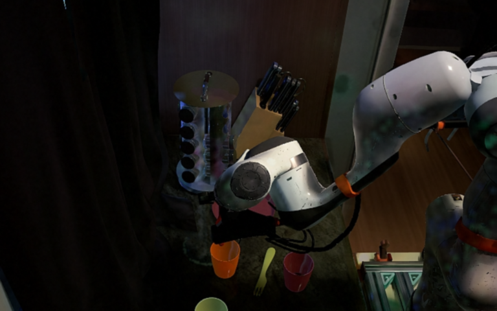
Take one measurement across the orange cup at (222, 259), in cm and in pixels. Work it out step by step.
Actual size ≈ 6.7 cm
Edge pixels: (212, 261), (238, 258)
Size in pixels = √((238 - 212)² + (261 - 258)²) = 26 px
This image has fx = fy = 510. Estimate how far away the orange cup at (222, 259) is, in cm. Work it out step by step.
Depth = focal length × actual size / size in pixels = 510 × 6.7 / 26 = 131.4 cm
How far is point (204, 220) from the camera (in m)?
1.48
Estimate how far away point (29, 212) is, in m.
0.67
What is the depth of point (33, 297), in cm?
68.5
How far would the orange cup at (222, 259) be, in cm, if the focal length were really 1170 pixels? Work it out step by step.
Depth = focal length × actual size / size in pixels = 1170 × 6.7 / 26 = 301.5 cm
